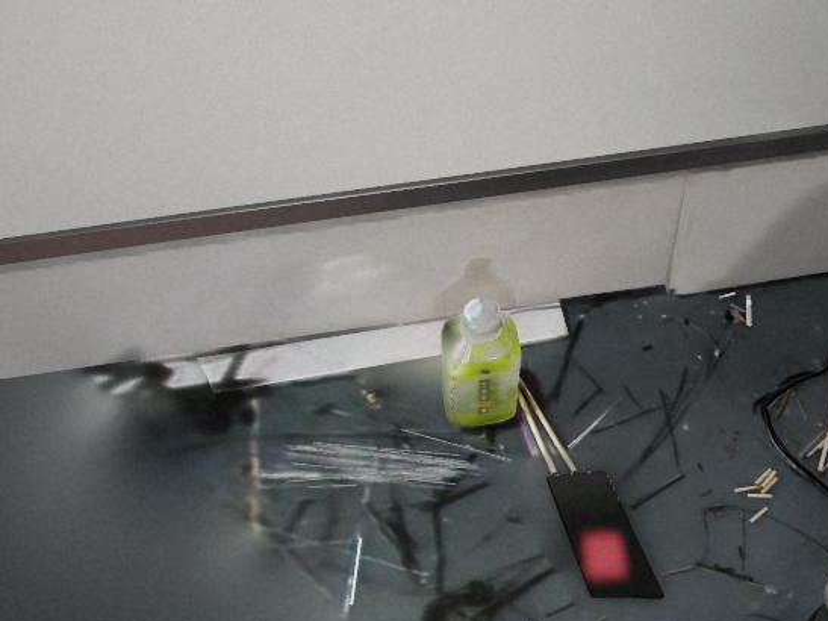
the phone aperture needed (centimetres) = 7.6
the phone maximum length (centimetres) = 16.6
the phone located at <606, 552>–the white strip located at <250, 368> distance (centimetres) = 53.3
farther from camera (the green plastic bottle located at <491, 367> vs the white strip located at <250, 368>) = white strip
